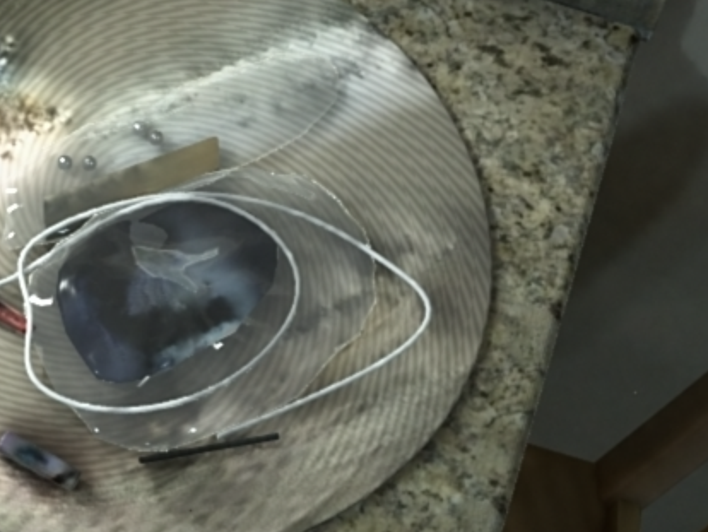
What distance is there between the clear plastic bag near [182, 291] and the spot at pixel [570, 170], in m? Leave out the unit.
0.28

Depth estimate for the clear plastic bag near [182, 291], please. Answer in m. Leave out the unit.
2.39

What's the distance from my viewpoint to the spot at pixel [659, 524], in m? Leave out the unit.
3.14

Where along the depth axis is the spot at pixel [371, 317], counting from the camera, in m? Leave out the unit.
2.43

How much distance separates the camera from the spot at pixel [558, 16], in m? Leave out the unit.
2.57

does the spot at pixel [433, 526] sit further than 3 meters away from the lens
no

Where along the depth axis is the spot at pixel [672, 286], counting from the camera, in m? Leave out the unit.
2.85

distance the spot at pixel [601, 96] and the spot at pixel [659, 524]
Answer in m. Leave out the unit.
0.68

